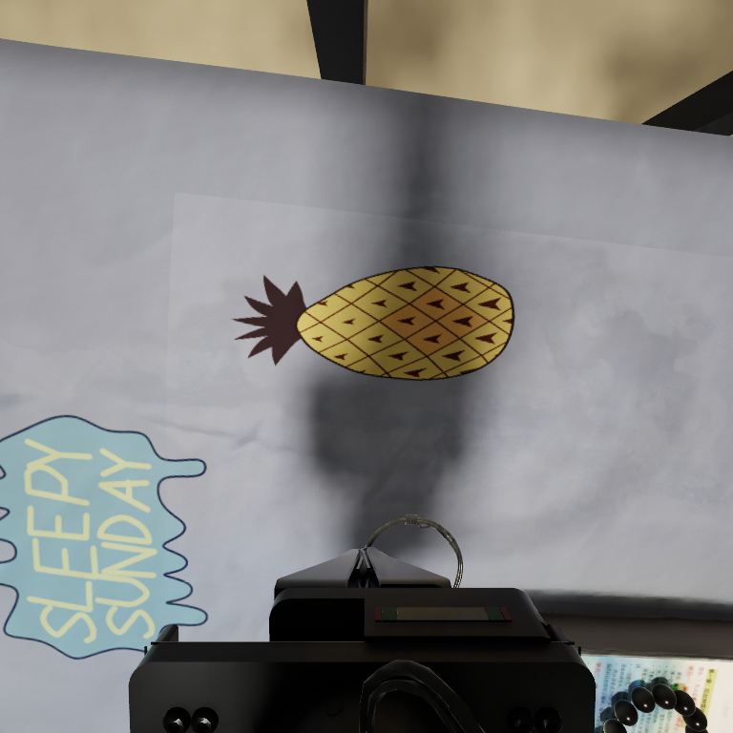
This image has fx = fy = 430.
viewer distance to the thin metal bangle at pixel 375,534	194 mm.
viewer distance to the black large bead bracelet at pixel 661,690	295 mm.
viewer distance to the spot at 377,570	137 mm.
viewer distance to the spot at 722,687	307 mm.
